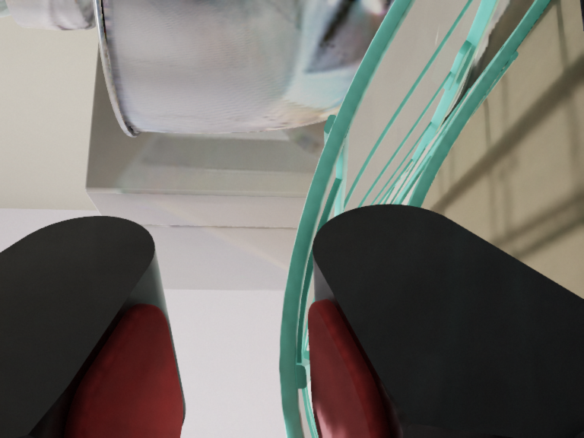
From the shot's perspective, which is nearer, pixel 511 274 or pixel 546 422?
pixel 546 422

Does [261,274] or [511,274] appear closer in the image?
[511,274]

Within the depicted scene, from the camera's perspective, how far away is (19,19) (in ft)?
1.208

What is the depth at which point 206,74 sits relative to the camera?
32.4cm

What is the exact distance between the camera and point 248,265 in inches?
33.08

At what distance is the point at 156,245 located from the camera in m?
0.746

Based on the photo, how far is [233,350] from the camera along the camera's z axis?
174.4 centimetres

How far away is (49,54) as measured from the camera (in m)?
1.011

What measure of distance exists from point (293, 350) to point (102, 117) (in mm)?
515

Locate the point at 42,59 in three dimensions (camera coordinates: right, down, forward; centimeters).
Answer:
(-37.1, -23.8, 102.7)

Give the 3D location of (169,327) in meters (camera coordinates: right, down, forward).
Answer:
(-0.021, 0.019, 0.121)

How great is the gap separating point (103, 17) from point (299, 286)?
21.8cm

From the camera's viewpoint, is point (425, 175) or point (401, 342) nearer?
point (401, 342)

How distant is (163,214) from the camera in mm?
639

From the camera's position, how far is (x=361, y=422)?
0.089 meters

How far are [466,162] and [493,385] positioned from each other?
0.913ft

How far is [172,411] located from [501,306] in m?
0.057

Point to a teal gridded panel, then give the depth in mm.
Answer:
(418, 186), 154 mm
